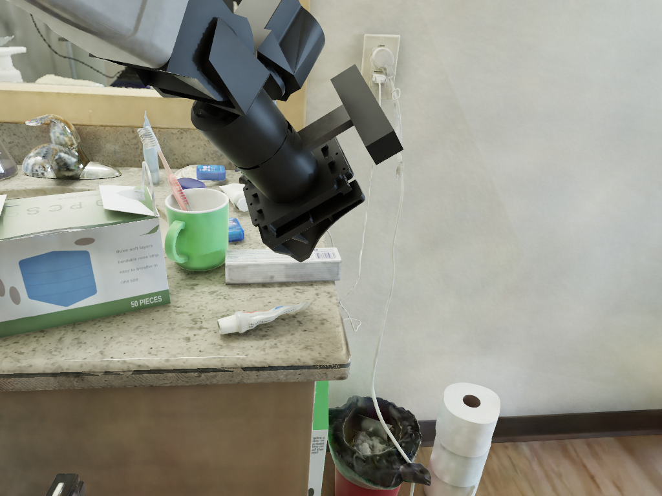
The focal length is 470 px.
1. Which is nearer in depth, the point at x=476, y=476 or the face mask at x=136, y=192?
face mask at x=136, y=192
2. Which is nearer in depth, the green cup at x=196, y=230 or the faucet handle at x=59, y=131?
green cup
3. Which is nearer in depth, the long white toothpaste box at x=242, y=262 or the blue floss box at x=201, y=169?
long white toothpaste box
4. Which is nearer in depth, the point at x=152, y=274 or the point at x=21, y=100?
point at x=152, y=274
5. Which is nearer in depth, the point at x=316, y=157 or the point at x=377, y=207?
point at x=316, y=157
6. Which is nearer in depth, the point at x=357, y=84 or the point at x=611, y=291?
point at x=357, y=84
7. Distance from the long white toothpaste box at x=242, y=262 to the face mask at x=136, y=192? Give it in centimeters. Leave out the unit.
14.2
